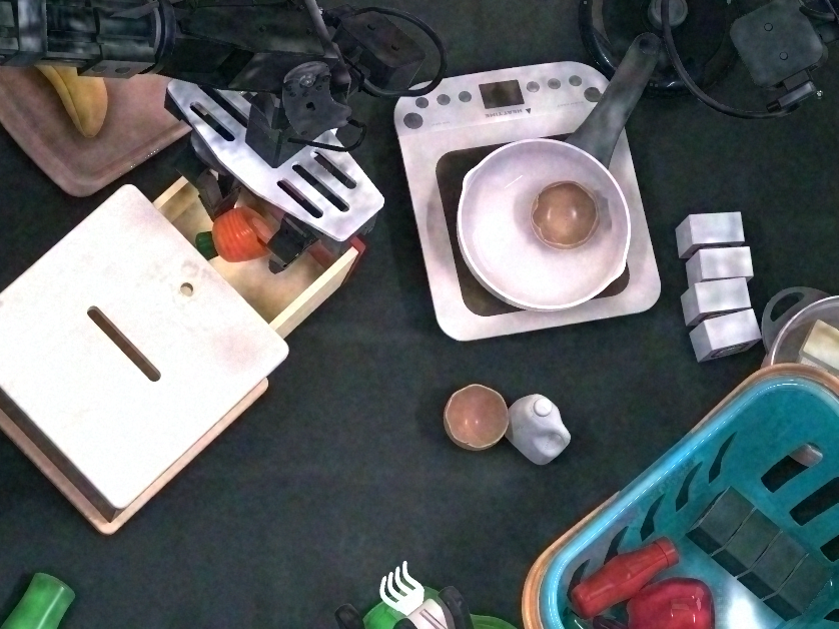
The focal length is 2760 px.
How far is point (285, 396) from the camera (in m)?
1.811
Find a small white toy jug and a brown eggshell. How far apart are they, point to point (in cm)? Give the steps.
Small white toy jug: pixel (534, 419), depth ≈ 176.7 cm
Brown eggshell: pixel (561, 209), depth ≈ 182.6 cm
Offset across the image ≈ 13.7 cm
Depth offset = 182.6 − 176.7 = 5.9 cm
Total distance = √(offset across the image² + depth offset²) = √(13.7² + 5.9²) = 14.9 cm
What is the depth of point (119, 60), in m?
1.460
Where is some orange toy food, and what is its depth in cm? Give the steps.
Position in the image: (228, 239)
Edge pixels: (227, 211), (242, 261)
Apparent size = √((242 − 227)² + (261 − 211)²) = 52 px
True size ≈ 3.3 cm
Depth = focal length × true size / apparent size = 2760 × 3.3 / 52 = 175.2 cm
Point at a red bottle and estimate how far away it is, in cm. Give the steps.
Position in the image: (624, 573)
Edge pixels: (610, 560), (635, 594)
Apparent size = √((635 − 610)² + (594 − 560)²) = 42 px
True size ≈ 2.8 cm
Depth = focal length × true size / apparent size = 2760 × 2.8 / 42 = 184.0 cm
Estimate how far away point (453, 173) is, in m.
1.833
